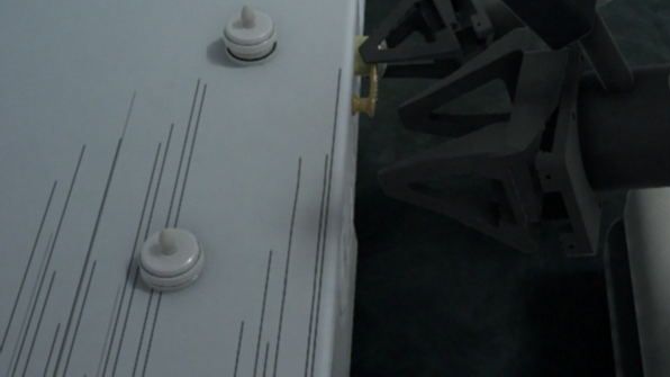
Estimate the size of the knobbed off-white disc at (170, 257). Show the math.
True span ~ 3.0 cm
Edges: (138, 257), (203, 257)
Apparent span = 203 - 138 = 65 px
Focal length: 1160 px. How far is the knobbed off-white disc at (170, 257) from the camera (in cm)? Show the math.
Depth = focal length * true span / apparent span = 1160 * 3.0 / 65 = 53.5 cm
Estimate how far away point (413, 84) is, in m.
1.331
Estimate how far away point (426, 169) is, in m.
0.539
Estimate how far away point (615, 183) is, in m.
0.527
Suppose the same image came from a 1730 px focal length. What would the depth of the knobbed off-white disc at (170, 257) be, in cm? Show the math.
Depth = focal length * true span / apparent span = 1730 * 3.0 / 65 = 79.8 cm
